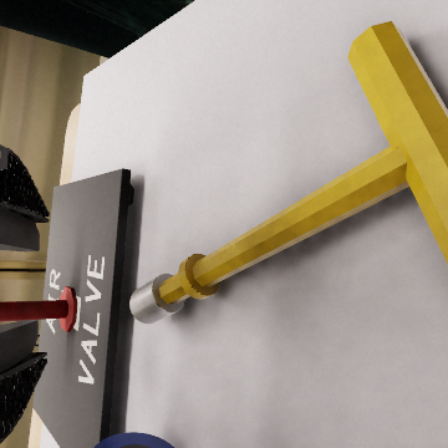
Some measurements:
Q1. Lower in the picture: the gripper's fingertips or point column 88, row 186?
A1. The gripper's fingertips

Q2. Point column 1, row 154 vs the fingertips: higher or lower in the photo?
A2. Higher

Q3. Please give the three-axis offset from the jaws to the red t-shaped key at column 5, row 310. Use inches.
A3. Left 1.6 inches / down 0.7 inches / forward 1.9 inches

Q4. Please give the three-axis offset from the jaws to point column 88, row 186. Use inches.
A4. Right 0.1 inches / up 2.6 inches / forward 2.5 inches

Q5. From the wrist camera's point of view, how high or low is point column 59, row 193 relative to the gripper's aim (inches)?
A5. Up 2.8 inches

